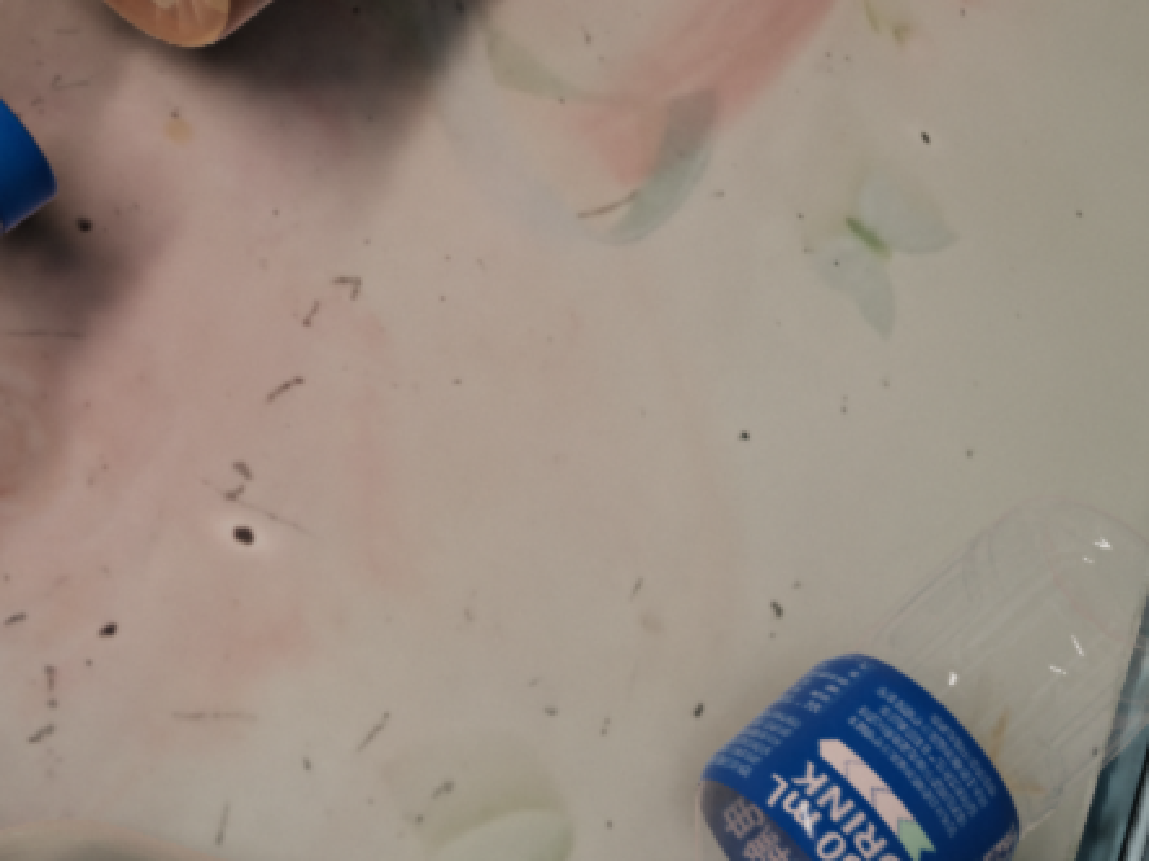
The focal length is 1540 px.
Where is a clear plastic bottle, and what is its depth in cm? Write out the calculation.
Pixel: (979, 755)
Edges: (853, 647), (1021, 838)
Apparent size = sqrt((1021 - 853)**2 + (838 - 647)**2) = 254 px
Real size ~ 5.7 cm
Depth = focal length * real size / apparent size = 1540 * 5.7 / 254 = 34.6 cm
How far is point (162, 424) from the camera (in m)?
0.360
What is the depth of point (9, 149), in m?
0.318
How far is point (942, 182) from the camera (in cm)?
43.7
